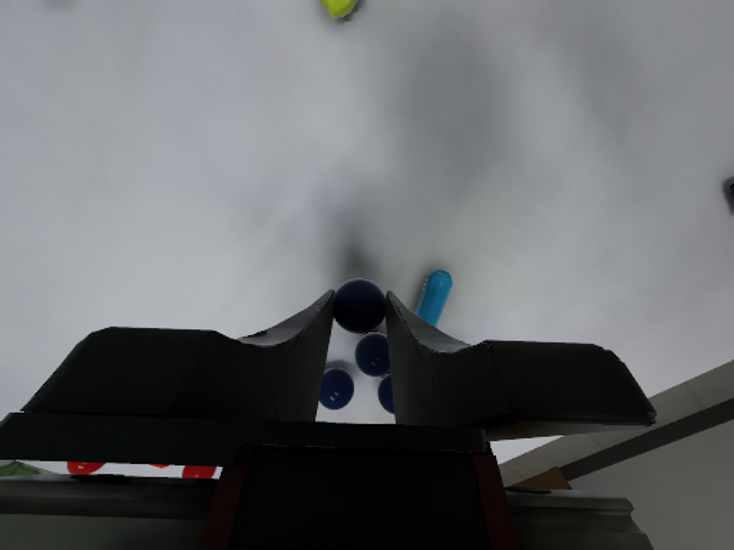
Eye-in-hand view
Give me the range from the camera to the dark blue ball located at (353, 295). Measure in cm. -> 12.7 centimeters
Of point (99, 338) and the blue stick located at (439, 281), which is a longer way from the camera? -> The blue stick located at (439, 281)
Is point (274, 113) more in the foreground than point (49, 345)? (Y/N) -> Y
Say the depth of point (316, 70). Measure in cm. -> 12.0 centimeters
